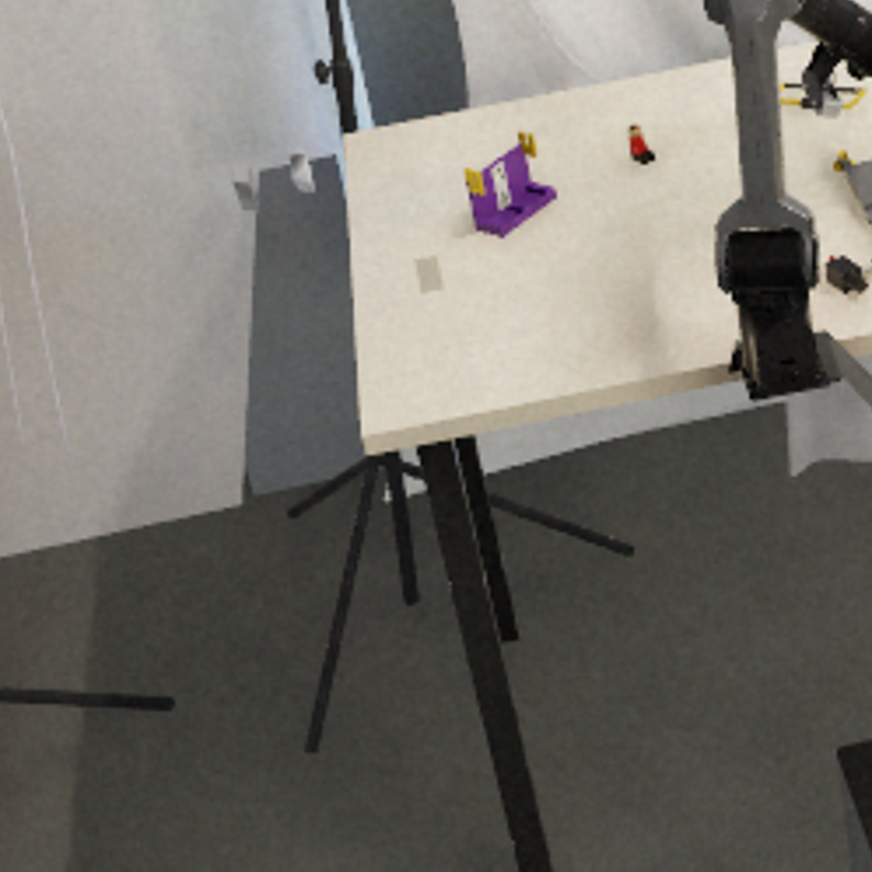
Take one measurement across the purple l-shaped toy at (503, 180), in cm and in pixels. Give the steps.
Actual span: about 7.7 cm
Endpoints: (490, 161), (528, 216)
Span in the image = sqrt((528 - 490)^2 + (216 - 161)^2) = 67 px
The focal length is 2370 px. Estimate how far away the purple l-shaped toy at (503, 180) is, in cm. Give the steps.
Depth = focal length * actual span / span in the image = 2370 * 7.7 / 67 = 272.4 cm
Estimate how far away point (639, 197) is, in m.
2.73
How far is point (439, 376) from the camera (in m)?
2.47
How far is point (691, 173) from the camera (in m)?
2.76
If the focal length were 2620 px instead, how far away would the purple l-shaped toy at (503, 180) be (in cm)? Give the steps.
Depth = focal length * actual span / span in the image = 2620 * 7.7 / 67 = 301.1 cm
